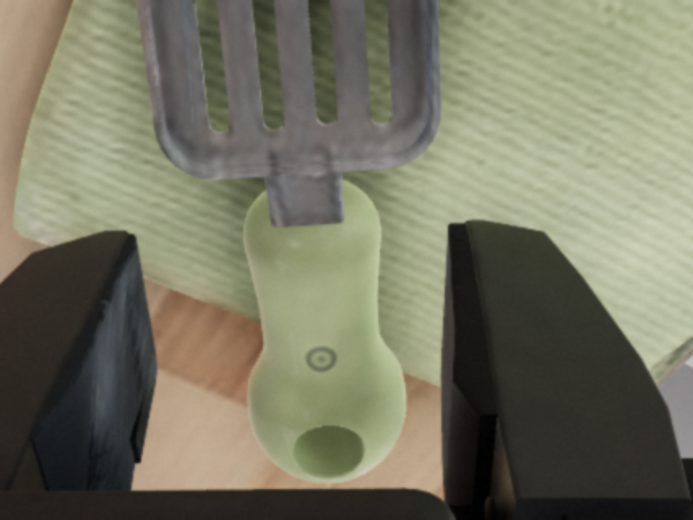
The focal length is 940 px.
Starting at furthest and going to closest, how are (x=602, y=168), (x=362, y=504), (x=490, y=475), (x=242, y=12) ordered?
(x=602, y=168) → (x=242, y=12) → (x=490, y=475) → (x=362, y=504)

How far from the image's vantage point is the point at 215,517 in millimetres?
45

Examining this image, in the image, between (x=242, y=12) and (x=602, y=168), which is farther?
(x=602, y=168)

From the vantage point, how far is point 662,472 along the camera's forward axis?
0.239 ft

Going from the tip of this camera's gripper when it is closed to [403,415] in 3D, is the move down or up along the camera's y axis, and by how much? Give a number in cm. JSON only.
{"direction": "down", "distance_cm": 1.9}

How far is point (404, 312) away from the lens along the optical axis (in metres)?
0.143

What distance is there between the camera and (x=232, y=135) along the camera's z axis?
0.359ft

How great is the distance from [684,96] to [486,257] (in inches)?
1.60

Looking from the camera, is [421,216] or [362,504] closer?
[362,504]

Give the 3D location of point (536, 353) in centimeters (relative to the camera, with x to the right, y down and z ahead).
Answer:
(1.7, 0.8, 8.4)

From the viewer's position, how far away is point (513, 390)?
80 mm

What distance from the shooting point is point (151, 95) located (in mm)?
106

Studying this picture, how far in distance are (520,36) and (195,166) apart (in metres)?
0.043

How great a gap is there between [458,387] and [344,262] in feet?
0.127

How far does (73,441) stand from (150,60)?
43 mm

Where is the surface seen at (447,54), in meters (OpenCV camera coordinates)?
(0.013, -0.026, 0.119)

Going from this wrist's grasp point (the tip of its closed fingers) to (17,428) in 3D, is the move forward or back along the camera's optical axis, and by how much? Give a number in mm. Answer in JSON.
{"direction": "back", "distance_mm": 36}

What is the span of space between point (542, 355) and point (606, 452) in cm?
1.2

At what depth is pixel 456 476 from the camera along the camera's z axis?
0.286ft

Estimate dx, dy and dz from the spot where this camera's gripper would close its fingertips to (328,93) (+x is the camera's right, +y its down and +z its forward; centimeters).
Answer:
(0.4, -2.5, 0.5)

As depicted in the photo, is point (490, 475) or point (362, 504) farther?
point (490, 475)

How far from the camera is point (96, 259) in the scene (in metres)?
0.106

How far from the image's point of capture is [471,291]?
94mm

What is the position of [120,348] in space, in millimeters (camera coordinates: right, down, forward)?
(-25, 10, 104)

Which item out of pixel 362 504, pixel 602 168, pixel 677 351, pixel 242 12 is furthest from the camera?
pixel 677 351

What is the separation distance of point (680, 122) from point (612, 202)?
0.014 meters

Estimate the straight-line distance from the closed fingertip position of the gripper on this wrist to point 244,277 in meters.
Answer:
0.025
